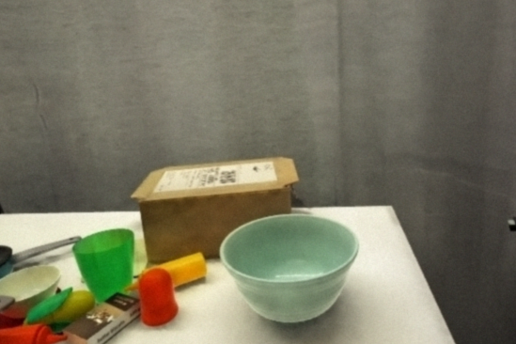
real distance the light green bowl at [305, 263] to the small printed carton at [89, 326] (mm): 273
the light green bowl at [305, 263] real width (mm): 159
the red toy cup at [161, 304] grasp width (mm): 40
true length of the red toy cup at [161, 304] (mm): 68
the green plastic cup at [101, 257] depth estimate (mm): 463
